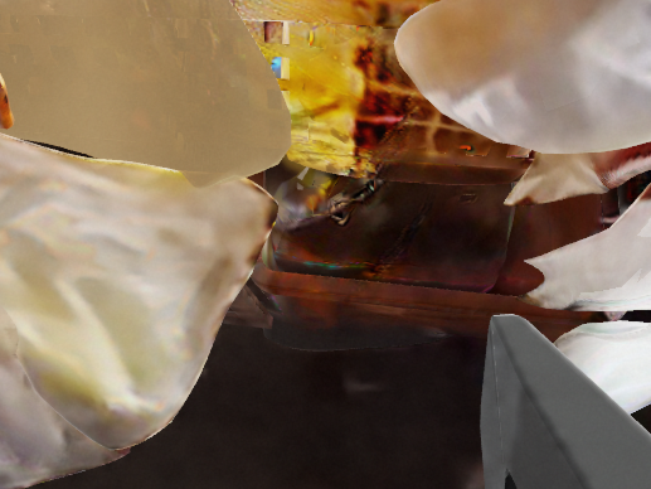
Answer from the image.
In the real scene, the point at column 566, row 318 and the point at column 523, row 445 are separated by 800 millimeters, point to point.
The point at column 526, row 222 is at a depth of 1168 millimeters.
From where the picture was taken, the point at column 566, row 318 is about 851 millimeters away.
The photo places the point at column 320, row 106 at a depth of 620 millimeters.
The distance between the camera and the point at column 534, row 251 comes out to 1156 millimeters.
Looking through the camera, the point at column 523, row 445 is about 76 millimeters away.
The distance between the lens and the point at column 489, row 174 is 675 millimeters.
